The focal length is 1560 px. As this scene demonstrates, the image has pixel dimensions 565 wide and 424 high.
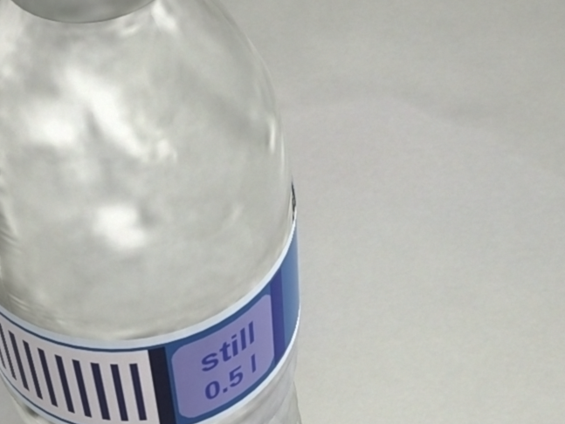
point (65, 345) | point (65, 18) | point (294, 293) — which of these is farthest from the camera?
point (294, 293)

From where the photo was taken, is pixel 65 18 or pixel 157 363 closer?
pixel 65 18

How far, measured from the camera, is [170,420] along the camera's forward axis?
28.7cm

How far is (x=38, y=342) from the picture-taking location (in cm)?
27.3

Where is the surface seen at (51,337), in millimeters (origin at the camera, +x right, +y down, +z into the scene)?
(-40, 22, 270)

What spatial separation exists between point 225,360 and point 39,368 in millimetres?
34

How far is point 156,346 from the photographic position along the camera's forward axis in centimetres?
27.0

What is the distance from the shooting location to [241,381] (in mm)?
289

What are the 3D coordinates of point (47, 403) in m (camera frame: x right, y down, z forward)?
(-0.044, 0.036, 0.289)

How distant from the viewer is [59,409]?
0.288m

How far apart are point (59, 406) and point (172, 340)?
0.032 m

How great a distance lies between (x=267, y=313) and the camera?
0.283m

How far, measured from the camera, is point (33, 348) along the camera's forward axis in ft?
0.906

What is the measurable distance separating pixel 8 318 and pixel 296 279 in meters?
0.056

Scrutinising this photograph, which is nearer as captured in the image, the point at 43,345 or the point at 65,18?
the point at 65,18

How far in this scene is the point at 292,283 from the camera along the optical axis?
11.52 inches

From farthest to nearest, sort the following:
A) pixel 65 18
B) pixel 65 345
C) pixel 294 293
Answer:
pixel 294 293, pixel 65 345, pixel 65 18

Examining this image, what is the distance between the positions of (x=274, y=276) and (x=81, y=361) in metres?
0.038

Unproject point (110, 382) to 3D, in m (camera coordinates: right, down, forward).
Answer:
(-0.031, 0.030, 0.277)

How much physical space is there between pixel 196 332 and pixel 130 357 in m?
0.012

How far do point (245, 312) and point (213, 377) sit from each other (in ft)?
0.049

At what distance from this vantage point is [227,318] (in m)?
0.273
